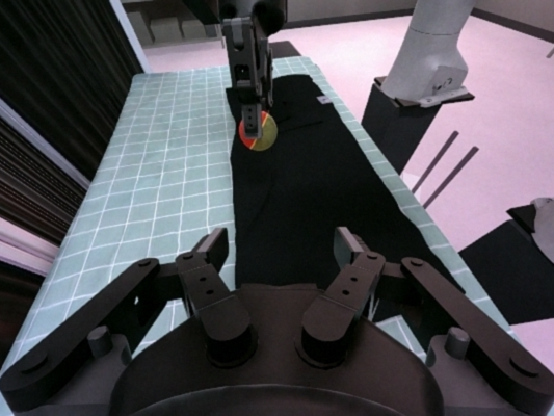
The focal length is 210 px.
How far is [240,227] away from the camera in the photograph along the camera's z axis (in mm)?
346

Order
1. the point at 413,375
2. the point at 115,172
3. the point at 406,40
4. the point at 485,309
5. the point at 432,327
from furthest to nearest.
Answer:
the point at 406,40 → the point at 115,172 → the point at 485,309 → the point at 432,327 → the point at 413,375

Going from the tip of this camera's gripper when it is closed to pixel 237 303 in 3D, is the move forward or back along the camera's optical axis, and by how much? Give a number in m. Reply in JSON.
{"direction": "back", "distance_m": 0.089}

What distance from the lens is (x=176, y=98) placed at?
0.617 m

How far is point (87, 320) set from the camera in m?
0.070

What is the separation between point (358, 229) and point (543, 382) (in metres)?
0.294

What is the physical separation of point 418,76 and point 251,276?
23.83 inches

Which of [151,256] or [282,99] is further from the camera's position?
[282,99]

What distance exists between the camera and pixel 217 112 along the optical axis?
563 mm

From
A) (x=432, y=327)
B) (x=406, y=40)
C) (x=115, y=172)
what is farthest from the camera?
(x=406, y=40)

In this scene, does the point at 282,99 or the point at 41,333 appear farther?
the point at 282,99

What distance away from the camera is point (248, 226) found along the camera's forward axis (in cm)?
34.5

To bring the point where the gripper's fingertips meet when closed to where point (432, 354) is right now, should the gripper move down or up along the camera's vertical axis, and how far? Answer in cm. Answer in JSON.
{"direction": "down", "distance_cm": 2.4}

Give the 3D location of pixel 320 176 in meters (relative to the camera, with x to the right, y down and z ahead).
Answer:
(0.085, -0.061, 0.408)

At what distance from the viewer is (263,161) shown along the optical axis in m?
0.437

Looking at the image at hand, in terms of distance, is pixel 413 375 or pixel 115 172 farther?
pixel 115 172

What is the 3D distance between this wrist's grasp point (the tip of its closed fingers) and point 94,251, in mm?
345

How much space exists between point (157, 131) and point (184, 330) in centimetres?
57.2

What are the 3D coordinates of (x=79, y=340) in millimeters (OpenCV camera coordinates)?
(-57, 39, 63)

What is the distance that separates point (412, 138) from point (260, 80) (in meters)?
0.612

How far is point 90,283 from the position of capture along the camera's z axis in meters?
0.307

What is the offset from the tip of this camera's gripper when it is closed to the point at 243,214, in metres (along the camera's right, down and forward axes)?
(-0.059, -0.010, 0.206)

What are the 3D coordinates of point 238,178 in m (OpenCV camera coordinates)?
(-0.074, -0.057, 0.412)

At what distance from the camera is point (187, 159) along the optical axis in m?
0.460

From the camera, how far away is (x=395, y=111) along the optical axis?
0.563 metres

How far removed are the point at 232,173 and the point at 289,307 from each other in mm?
370

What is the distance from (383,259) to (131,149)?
0.559 meters
